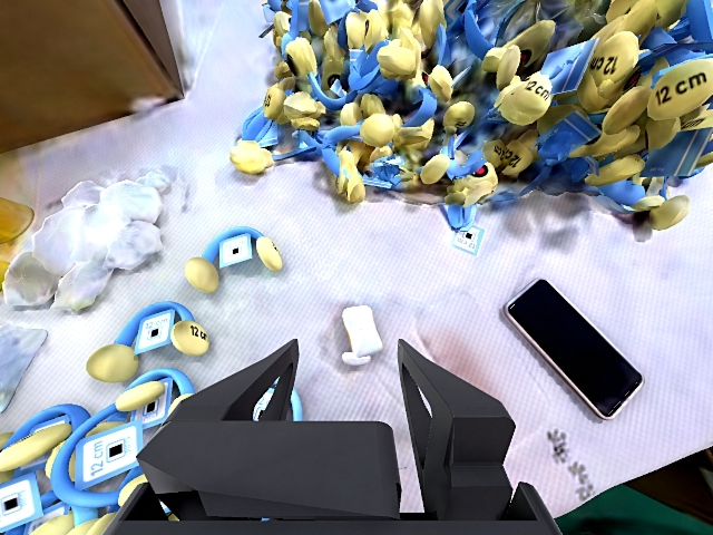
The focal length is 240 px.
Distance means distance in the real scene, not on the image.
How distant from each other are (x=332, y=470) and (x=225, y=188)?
407 millimetres

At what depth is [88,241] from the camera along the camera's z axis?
1.014 ft

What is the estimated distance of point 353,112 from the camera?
0.32 metres

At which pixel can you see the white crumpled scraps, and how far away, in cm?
(96,239), 31.0 cm

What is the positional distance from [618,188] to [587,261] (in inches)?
4.16

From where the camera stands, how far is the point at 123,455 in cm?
23.7

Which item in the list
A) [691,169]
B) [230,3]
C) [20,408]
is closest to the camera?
[691,169]

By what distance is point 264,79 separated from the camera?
441mm

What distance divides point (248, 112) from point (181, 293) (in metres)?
0.32

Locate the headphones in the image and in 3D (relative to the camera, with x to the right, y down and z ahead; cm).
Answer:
[188, 338], at (-18.4, 7.8, 26.3)

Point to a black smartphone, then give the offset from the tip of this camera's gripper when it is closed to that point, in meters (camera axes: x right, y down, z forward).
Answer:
(616, 375), offset (0.309, 0.075, 0.127)

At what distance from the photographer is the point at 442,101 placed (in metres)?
0.32

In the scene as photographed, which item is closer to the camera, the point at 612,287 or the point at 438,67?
the point at 438,67

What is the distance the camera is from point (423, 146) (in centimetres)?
34.1

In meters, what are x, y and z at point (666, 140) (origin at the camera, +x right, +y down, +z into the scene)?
(0.350, -0.143, 0.271)

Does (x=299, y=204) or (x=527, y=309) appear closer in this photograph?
(x=527, y=309)

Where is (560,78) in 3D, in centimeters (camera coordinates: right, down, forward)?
(20.4, -18.9, 24.0)

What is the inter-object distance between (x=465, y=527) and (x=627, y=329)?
412 millimetres

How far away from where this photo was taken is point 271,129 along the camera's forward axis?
15.60 inches

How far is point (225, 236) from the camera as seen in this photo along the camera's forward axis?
0.33 m
